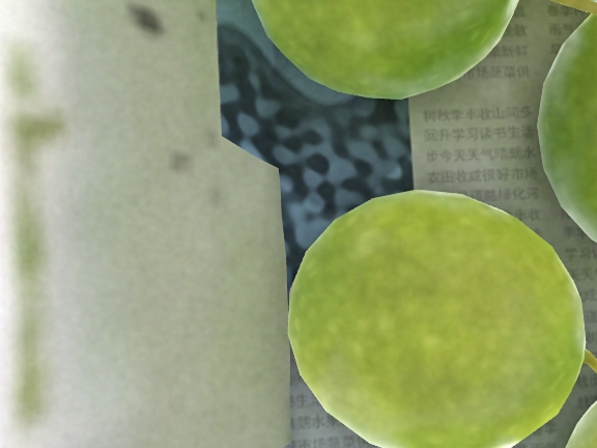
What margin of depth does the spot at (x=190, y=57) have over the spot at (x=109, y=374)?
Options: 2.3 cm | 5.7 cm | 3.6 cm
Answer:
2.3 cm
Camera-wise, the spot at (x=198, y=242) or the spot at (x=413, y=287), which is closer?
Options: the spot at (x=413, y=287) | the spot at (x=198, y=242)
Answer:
the spot at (x=413, y=287)
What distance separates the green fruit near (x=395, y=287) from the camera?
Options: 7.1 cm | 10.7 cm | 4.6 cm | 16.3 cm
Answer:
10.7 cm
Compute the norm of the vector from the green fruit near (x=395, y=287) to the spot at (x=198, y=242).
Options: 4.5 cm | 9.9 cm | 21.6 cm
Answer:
4.5 cm
